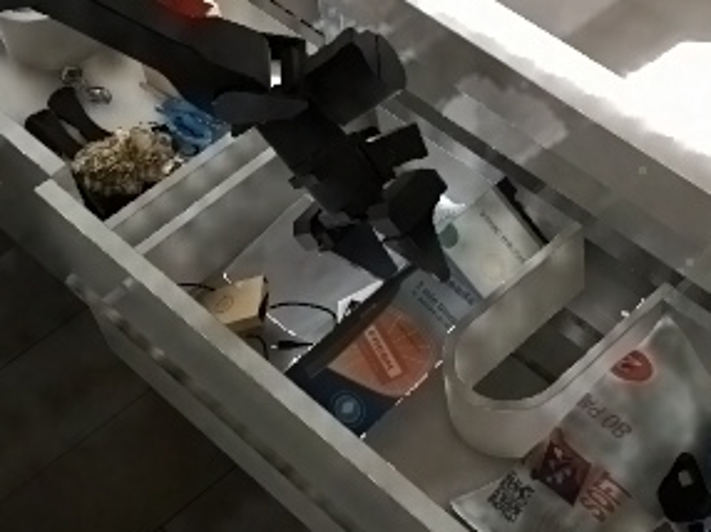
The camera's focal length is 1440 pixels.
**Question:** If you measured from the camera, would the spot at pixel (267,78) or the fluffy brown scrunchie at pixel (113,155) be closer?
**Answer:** spot at pixel (267,78)

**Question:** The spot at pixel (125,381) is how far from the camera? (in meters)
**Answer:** 2.2

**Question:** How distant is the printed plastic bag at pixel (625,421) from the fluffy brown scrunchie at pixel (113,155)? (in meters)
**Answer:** 0.6

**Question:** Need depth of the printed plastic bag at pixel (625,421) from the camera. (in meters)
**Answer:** 1.2

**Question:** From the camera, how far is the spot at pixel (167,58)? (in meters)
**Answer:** 1.2

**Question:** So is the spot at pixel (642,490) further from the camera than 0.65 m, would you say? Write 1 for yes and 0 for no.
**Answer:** 1

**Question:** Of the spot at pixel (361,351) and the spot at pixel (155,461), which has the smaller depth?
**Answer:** spot at pixel (361,351)

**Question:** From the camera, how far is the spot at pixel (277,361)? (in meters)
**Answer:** 1.4

